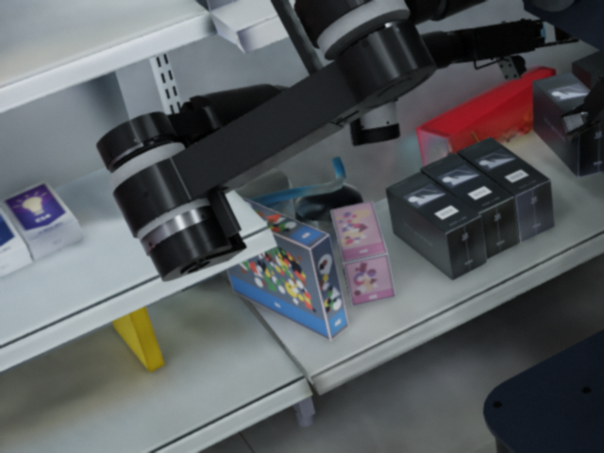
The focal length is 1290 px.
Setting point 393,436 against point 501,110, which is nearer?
point 393,436

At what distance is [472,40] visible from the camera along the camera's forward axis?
5.134 ft

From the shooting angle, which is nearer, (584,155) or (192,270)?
(192,270)

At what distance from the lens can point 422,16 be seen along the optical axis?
118.6 centimetres

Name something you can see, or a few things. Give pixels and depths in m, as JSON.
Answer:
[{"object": "pink box", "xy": [374, 272], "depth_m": 2.140}, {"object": "yellow wedge", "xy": [139, 333], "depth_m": 2.086}, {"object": "black box", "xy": [495, 234], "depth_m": 2.194}]

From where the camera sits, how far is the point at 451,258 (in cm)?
215.6

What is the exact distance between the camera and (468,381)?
222.0 centimetres

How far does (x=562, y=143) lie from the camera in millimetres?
2218

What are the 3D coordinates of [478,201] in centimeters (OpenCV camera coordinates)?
(29.8, -4.2, 218.1)

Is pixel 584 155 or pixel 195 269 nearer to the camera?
pixel 195 269

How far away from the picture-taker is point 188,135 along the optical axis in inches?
49.66

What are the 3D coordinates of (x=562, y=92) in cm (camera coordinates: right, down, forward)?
(45.1, -23.1, 223.4)

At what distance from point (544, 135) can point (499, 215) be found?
20.6 cm

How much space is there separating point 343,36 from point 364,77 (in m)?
0.04

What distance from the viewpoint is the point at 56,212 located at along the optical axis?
6.436 feet

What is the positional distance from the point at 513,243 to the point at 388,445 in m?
0.41

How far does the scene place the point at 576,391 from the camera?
1.78 m

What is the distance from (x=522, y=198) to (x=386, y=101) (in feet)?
3.37
